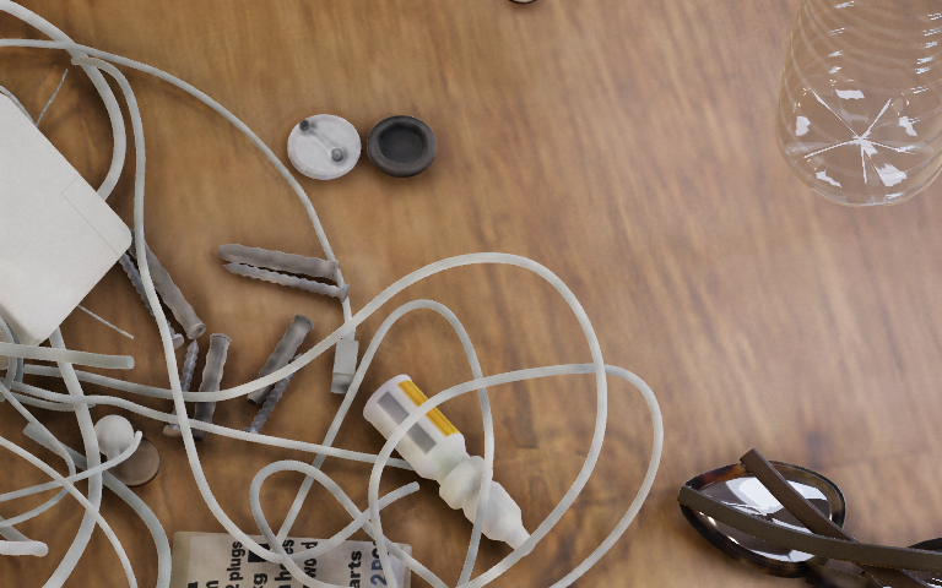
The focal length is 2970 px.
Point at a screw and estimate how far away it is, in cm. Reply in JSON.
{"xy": [272, 276], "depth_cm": 105.5}
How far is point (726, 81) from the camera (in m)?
1.116
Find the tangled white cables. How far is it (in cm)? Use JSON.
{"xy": [114, 433], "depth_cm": 100.4}
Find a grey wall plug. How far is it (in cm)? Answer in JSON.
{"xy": [269, 261], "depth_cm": 105.6}
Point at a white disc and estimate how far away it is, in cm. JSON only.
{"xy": [329, 135], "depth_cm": 108.7}
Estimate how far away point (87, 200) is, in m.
1.039
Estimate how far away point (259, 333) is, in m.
1.048
